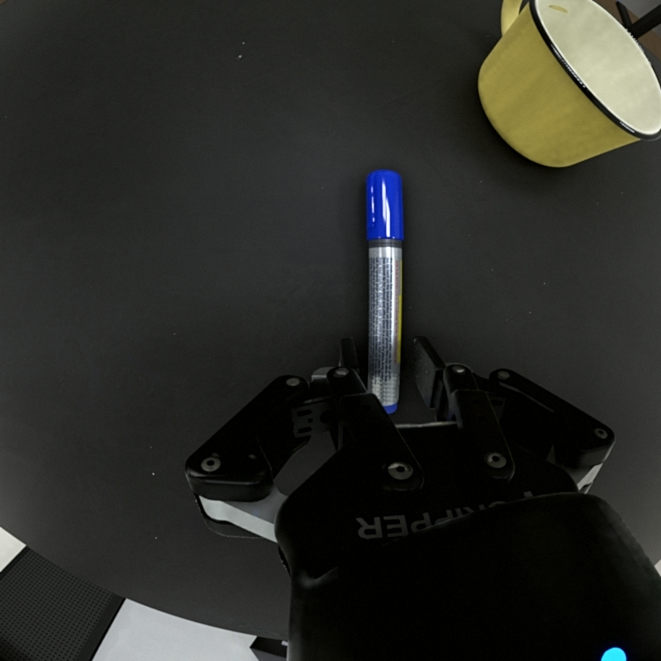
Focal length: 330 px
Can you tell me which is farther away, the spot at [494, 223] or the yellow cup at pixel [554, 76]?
the spot at [494, 223]
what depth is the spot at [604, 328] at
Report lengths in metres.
~0.180 m
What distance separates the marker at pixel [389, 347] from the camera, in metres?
~0.161 m
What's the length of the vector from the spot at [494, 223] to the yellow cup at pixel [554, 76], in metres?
~0.095 m
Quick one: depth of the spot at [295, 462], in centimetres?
~18.8 cm
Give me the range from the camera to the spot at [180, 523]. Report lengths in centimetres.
~19.6 cm
